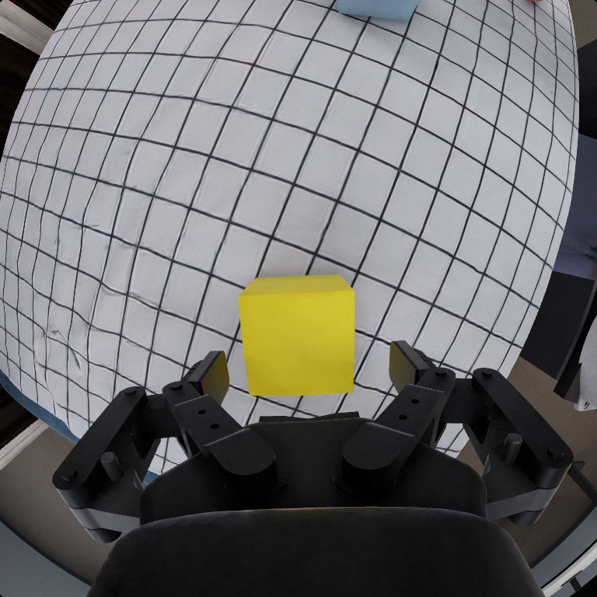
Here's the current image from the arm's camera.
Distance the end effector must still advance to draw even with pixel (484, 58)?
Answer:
Close to 9.4 cm.
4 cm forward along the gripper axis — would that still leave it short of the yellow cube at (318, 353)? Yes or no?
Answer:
no
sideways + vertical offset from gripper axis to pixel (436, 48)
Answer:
12.8 cm to the right and 26.4 cm up in the gripper's frame.
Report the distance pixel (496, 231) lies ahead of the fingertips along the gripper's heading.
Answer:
Estimated 9.4 cm.
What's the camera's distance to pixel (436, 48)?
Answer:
It's about 18.6 cm away.
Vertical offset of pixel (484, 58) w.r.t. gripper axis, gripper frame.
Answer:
Go 27.0 cm up.
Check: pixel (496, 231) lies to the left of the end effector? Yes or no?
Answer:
no
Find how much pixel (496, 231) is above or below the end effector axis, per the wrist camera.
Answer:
You need 7.8 cm up.
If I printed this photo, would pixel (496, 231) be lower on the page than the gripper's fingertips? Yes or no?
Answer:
No.
